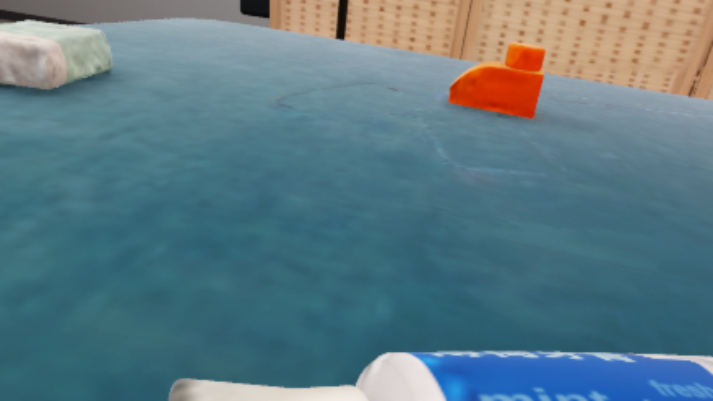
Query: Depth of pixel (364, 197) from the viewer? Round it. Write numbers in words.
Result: twenty-one centimetres
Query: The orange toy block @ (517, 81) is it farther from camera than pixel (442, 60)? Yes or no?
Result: no
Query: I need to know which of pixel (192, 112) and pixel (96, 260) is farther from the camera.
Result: pixel (192, 112)
